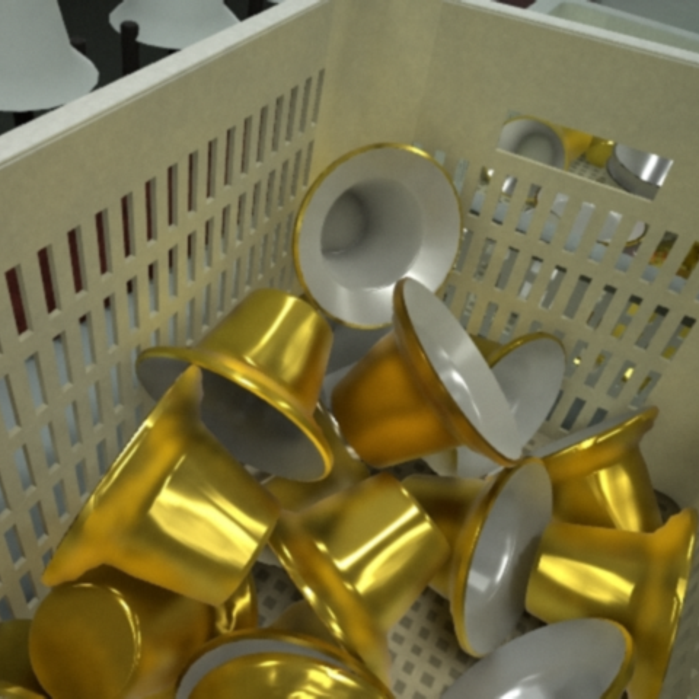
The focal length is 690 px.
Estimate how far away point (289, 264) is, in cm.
44.7
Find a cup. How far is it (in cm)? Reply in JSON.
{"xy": [373, 229], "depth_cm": 44.0}
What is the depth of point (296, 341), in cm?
31.5
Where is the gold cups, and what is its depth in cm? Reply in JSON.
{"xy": [187, 508], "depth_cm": 25.4}
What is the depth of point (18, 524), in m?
0.298
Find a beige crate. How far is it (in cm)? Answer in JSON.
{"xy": [494, 60], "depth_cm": 35.3}
